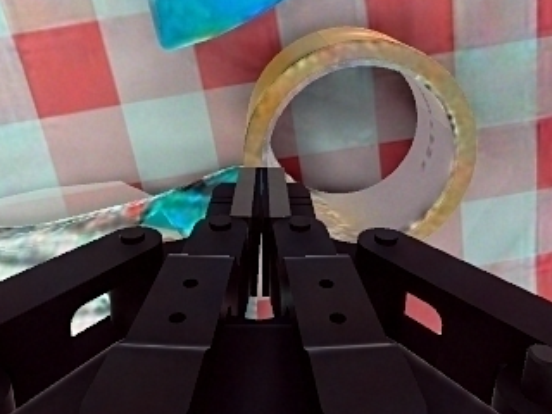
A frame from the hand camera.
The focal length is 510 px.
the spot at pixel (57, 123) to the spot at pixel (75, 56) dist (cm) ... 3.5
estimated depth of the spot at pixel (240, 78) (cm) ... 23.9
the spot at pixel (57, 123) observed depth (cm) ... 24.6
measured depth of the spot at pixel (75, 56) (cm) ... 23.2
